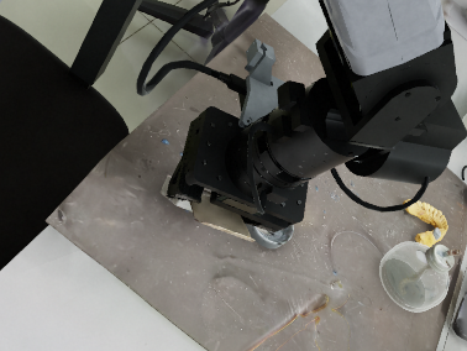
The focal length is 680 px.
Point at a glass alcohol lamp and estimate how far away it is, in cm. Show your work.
Pixel: (409, 273)
Opposite edges: (391, 248), (435, 306)
Apparent span = sqrt((435 - 391)^2 + (306 - 248)^2) = 73 px
Physical span ≈ 7.2 cm
Distance from the camera = focal length * physical span / apparent span = 680 * 7.2 / 73 = 67.1 cm
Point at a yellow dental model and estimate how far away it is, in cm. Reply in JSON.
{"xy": [439, 229], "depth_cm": 78.1}
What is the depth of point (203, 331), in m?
0.565
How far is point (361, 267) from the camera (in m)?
0.706
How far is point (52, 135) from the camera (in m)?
0.999
